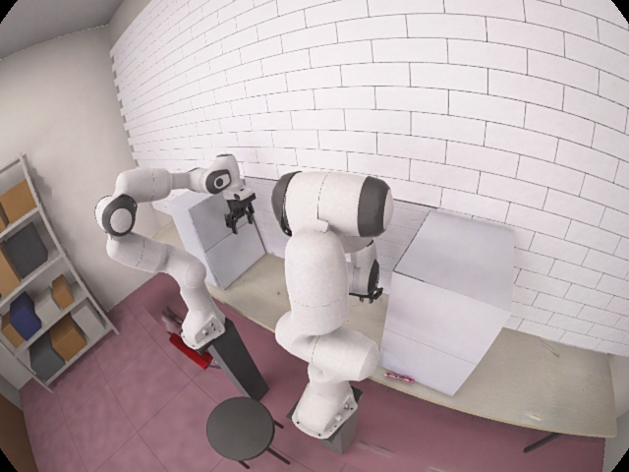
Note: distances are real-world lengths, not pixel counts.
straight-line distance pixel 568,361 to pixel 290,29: 66.0 inches
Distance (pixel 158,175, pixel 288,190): 20.3 inches
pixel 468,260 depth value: 23.2 inches
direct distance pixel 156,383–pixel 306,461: 47.7 inches
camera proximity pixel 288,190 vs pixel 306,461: pixel 288,190
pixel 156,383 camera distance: 58.2 inches
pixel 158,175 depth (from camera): 27.2 inches
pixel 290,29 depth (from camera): 28.6 inches
